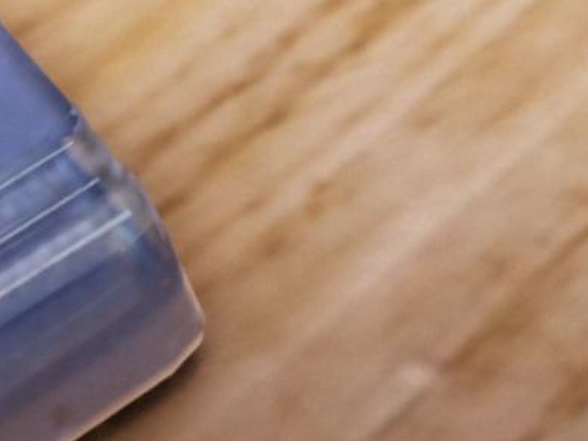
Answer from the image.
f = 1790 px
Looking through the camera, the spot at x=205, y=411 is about 14.3 cm away.
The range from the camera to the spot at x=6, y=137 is 12.9 cm.
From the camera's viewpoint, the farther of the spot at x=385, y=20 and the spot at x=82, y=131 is the spot at x=385, y=20.
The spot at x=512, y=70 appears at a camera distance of 16.1 cm.
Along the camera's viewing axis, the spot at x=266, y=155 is 15.6 cm out.
